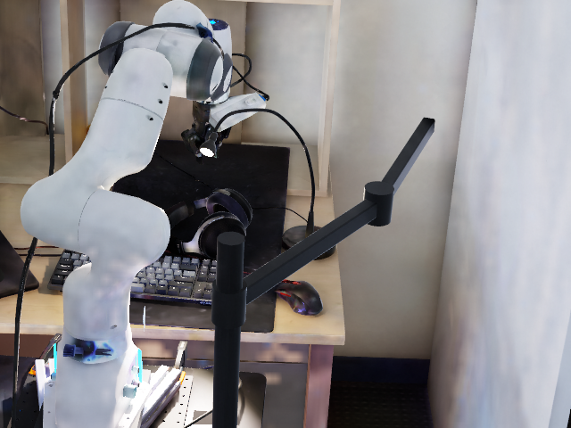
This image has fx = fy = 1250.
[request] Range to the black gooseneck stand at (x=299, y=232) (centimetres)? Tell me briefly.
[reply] About 277 centimeters.
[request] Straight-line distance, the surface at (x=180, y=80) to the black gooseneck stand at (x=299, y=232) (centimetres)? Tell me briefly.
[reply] Somewhere around 72 centimeters.
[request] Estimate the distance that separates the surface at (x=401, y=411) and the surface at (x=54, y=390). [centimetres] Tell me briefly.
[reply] Around 149 centimeters, point to point.
